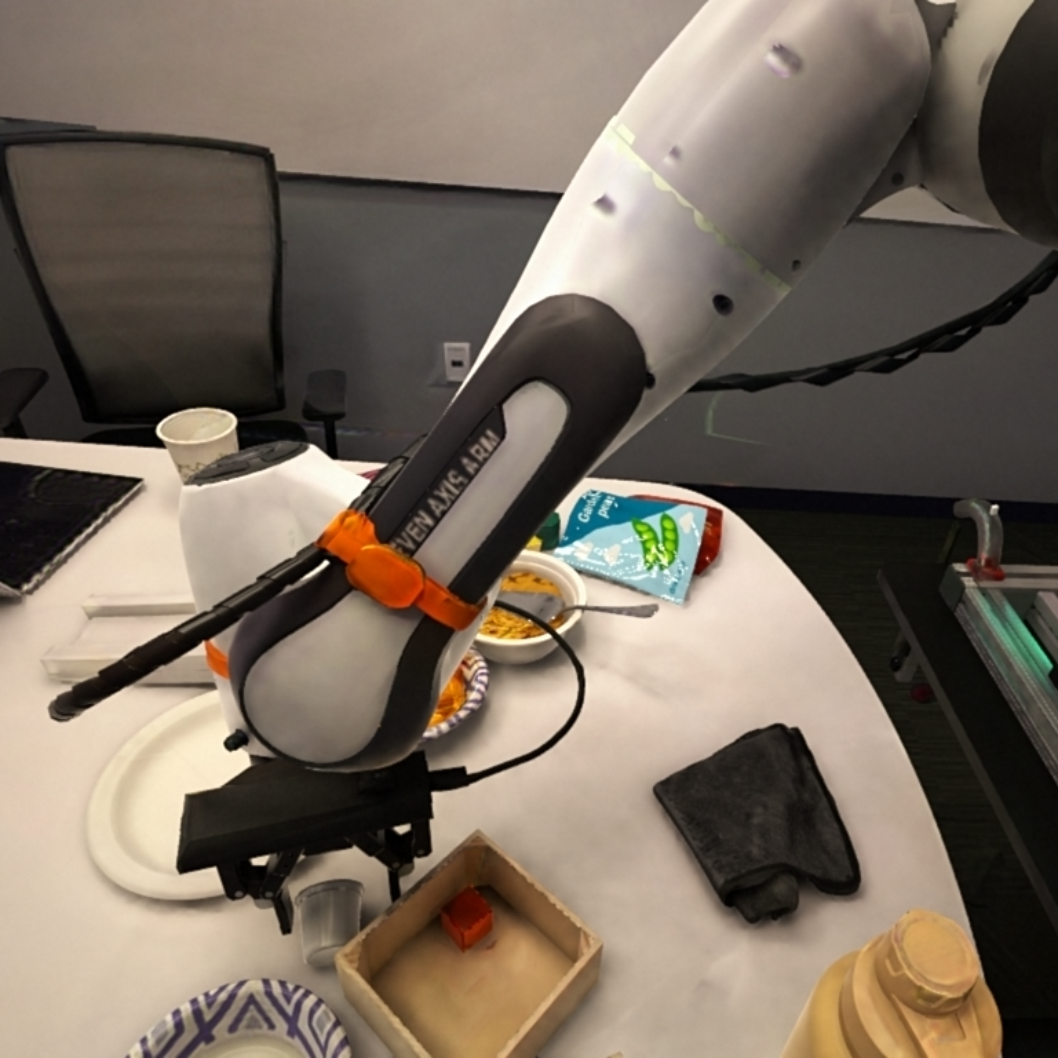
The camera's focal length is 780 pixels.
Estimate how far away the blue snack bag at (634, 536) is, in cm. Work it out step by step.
Actual size ≈ 17.4 cm
Edge pixels: (569, 515), (695, 557)
Apparent size = √((695 − 569)² + (557 − 515)²) = 133 px
Depth = focal length × actual size ÷ apparent size = 780 × 17.4 ÷ 133 = 102.0 cm
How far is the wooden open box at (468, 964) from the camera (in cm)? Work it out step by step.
Actual size ≈ 14.1 cm
Edge pixels: (405, 892), (542, 1048)
Apparent size = √((542 − 405)² + (1048 − 892)²) = 208 px
Depth = focal length × actual size ÷ apparent size = 780 × 14.1 ÷ 208 = 52.9 cm
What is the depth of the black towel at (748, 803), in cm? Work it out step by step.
Actual size ≈ 14.6 cm
Edge pixels: (720, 749), (798, 897)
Apparent size = √((798 − 720)² + (897 − 749)²) = 167 px
Depth = focal length × actual size ÷ apparent size = 780 × 14.6 ÷ 167 = 68.2 cm
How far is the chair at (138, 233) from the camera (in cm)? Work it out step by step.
Actual size ≈ 61.8 cm
Edge pixels: (138, 131), (138, 423)
Apparent size = 423 − 131 = 292 px
Depth = focal length × actual size ÷ apparent size = 780 × 61.8 ÷ 292 = 165.1 cm
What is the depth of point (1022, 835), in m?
0.608
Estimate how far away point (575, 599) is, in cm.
85.4
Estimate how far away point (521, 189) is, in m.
1.887
